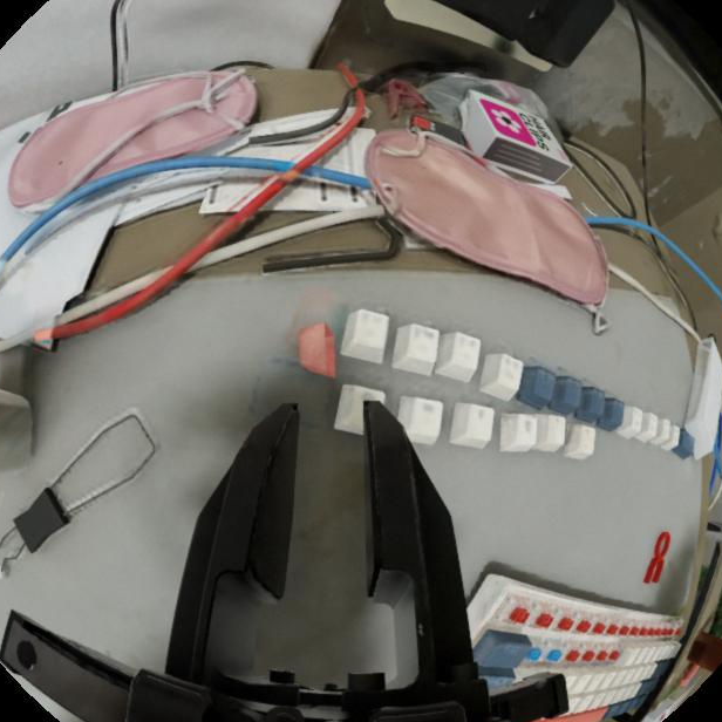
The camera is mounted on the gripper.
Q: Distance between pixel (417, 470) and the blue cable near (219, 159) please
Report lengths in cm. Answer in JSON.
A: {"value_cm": 15.2}
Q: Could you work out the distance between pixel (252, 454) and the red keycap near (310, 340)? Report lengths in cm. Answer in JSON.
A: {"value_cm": 6.0}
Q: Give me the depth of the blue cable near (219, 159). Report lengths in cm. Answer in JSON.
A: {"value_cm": 12.3}
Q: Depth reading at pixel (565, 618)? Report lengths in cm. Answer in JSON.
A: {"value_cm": 10.2}
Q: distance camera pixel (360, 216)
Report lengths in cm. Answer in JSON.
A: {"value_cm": 14.6}
